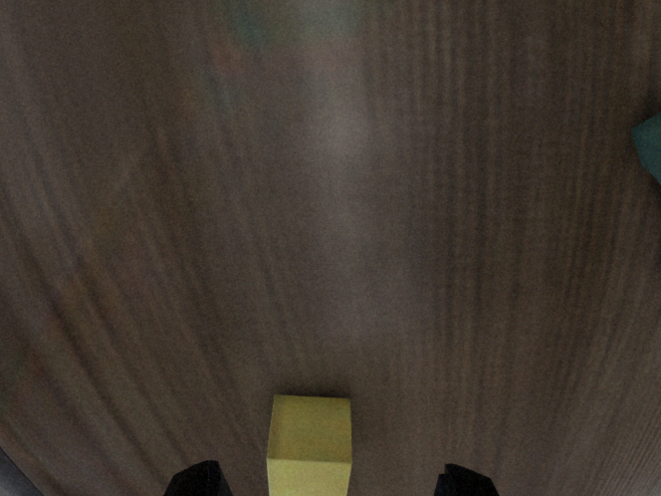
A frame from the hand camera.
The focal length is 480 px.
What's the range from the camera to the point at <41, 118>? The point at <41, 118> has a depth from the camera of 0.120 metres.
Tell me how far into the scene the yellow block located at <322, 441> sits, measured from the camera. The depth of the yellow block located at <322, 441> is 0.155 metres.
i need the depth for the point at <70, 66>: The camera depth at the point at <70, 66> is 0.113 metres.
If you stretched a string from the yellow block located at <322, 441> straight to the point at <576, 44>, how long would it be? The yellow block located at <322, 441> and the point at <576, 44> sit about 0.148 metres from each other.
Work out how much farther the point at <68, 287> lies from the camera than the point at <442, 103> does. The depth of the point at <68, 287> exceeds that of the point at <442, 103> by 0.031 metres.
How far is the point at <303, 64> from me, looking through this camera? The range from the camera to the point at <303, 64> is 0.115 metres.
